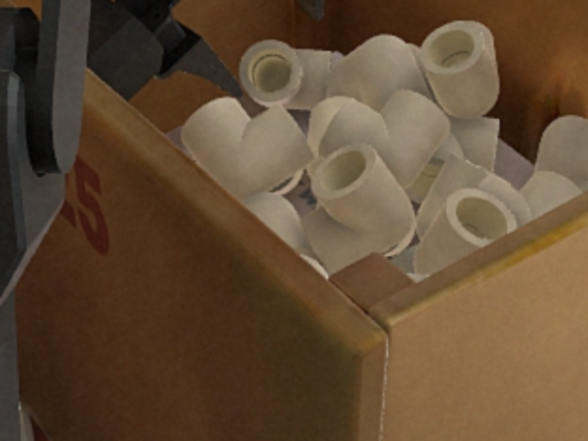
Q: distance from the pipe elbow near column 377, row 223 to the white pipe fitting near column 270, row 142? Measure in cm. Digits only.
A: 6.7
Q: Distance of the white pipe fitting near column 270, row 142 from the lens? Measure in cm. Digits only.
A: 63.5
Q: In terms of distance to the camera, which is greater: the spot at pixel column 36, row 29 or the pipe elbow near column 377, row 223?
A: pipe elbow near column 377, row 223
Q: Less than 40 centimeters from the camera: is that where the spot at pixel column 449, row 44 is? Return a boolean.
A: False
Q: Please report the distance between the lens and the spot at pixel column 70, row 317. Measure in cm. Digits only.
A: 66.1
